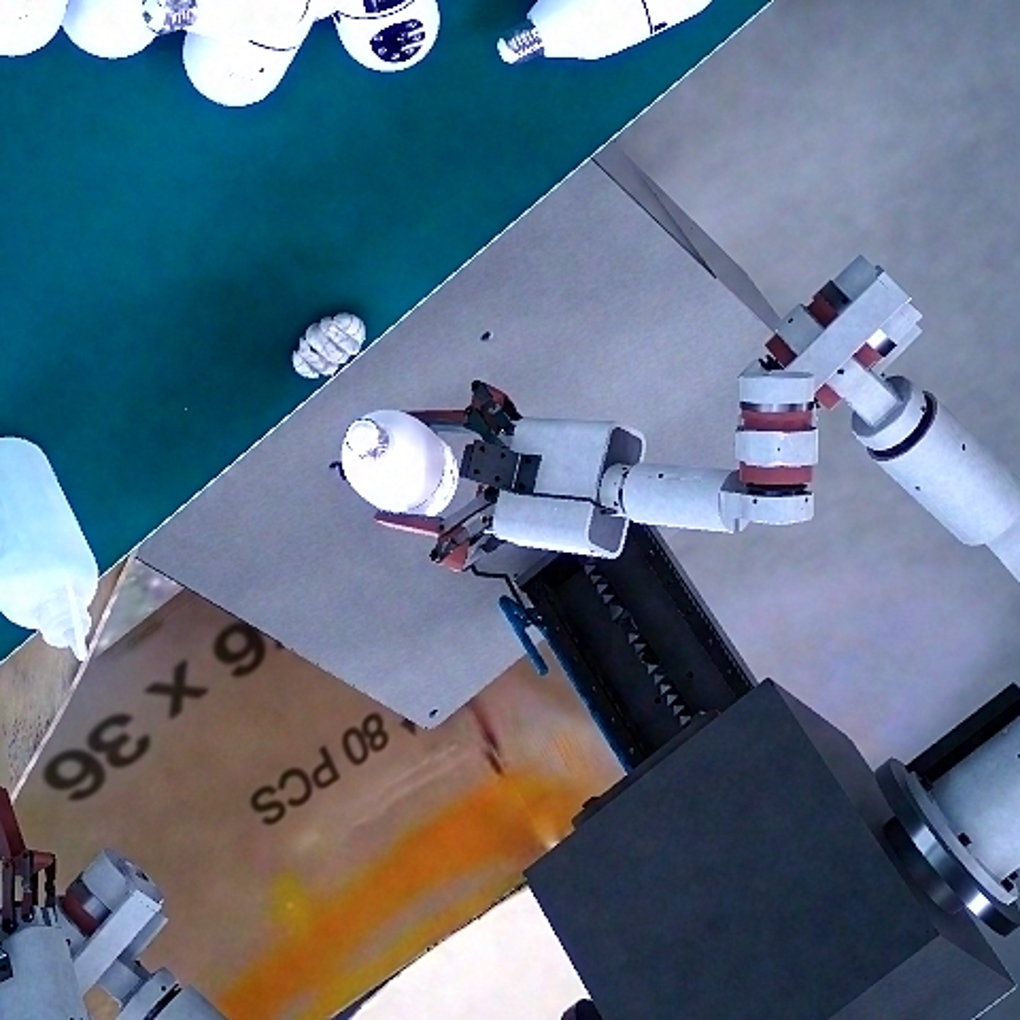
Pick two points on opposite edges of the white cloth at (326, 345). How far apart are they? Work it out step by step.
True size ≈ 5.8 cm
Edges: (297, 369), (359, 319)
Size in pixels = √((359 - 297)² + (369 - 319)²) = 80 px
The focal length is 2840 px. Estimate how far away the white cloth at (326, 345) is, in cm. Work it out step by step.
Depth = focal length · true size / size in pixels = 2840 · 5.8 / 80 = 205.9 cm
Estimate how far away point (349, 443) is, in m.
1.891
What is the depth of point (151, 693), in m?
3.260
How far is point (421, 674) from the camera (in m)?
2.932
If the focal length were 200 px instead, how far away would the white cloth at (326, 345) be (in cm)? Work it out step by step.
Depth = focal length · true size / size in pixels = 200 · 5.8 / 80 = 14.5 cm
